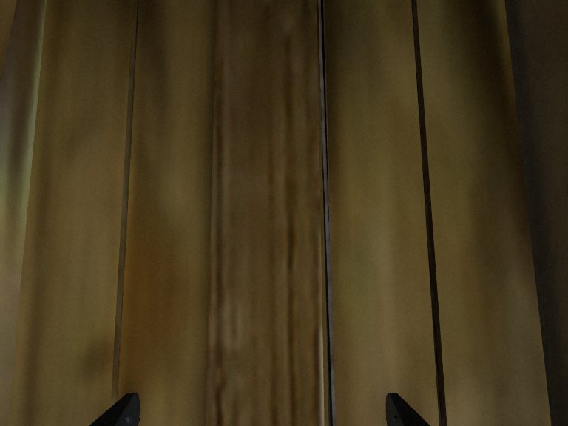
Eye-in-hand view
Q: i need the depth for the light brown wooden stick at pixel x=264, y=81
A: 167 millimeters
Q: depth of point x=176, y=72
A: 187 millimeters
Q: need distance the light brown wooden stick at pixel x=264, y=81 to point x=285, y=422
A: 98 millimeters
Q: How far from the camera would you say the wooden slat at pixel x=68, y=163 is?
A: 180 millimeters
Q: Can you measure point x=155, y=268 to the wooden slat at pixel x=68, y=163?
A: 46 millimeters
Q: Range to point x=259, y=122?
A: 165 millimeters
Q: Point x=452, y=78 is how far from the camera?
A: 185 millimeters
